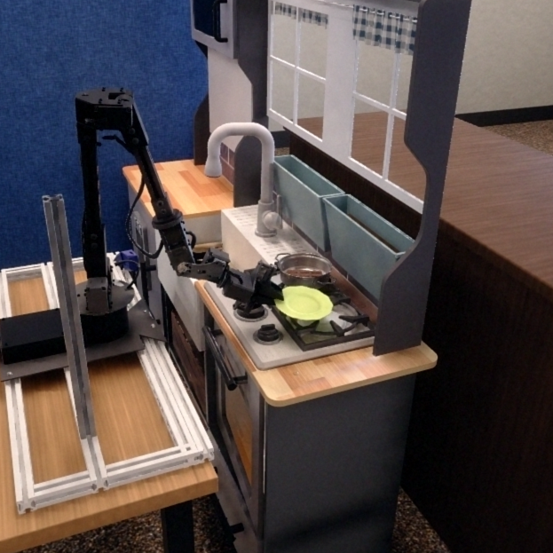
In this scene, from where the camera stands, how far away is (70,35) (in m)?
1.644

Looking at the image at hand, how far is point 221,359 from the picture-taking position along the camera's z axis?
1096 mm

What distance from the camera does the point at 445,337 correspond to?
1.229m

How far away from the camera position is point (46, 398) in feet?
3.024

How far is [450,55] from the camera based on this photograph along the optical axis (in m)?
0.836

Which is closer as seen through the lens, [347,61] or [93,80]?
[347,61]

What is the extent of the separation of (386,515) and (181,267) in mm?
632

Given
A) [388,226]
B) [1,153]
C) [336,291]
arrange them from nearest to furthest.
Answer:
[388,226], [336,291], [1,153]

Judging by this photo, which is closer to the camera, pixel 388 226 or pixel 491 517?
pixel 388 226

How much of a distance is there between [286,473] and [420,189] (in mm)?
600

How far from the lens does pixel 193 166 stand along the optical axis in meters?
1.829

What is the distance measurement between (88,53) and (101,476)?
1253mm

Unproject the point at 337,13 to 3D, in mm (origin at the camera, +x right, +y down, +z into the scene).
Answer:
(105, -451, 1114)

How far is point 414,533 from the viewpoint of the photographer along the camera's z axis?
54.31 inches

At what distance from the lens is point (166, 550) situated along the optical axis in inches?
33.96

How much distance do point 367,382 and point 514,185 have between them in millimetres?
585

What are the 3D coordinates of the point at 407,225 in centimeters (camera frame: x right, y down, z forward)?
(25.9, -10.0, 128.3)
